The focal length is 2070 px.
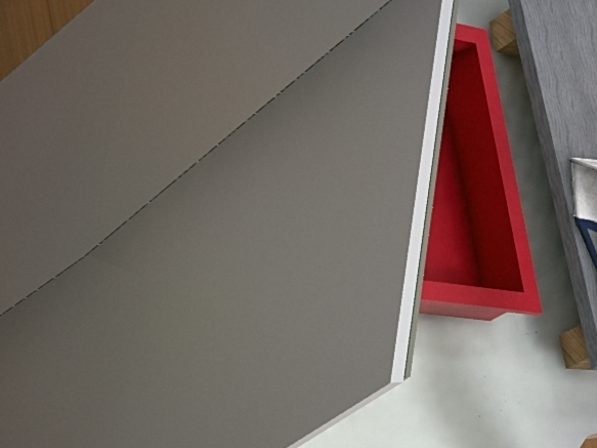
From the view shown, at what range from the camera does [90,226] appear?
205.2 centimetres

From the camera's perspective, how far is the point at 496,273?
228.7cm

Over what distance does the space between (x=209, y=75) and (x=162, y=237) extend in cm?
17.2

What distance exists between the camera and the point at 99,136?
213.9 centimetres

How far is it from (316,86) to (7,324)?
0.546 m

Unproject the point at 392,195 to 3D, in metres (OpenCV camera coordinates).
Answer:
(0.070, -0.021, 1.541)

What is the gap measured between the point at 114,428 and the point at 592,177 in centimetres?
79.5

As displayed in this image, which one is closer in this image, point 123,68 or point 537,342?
point 123,68

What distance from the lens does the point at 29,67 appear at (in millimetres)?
2434

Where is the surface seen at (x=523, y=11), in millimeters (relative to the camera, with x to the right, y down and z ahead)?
(264, -248, 2417)

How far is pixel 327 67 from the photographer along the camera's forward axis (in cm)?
174.0

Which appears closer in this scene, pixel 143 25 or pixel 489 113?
pixel 143 25

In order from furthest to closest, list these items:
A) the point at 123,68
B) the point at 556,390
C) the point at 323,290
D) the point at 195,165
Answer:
1. the point at 556,390
2. the point at 123,68
3. the point at 195,165
4. the point at 323,290

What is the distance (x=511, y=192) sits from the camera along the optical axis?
2.297m

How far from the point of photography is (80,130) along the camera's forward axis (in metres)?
2.195

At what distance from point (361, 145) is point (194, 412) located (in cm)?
25.8

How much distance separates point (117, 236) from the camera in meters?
1.983
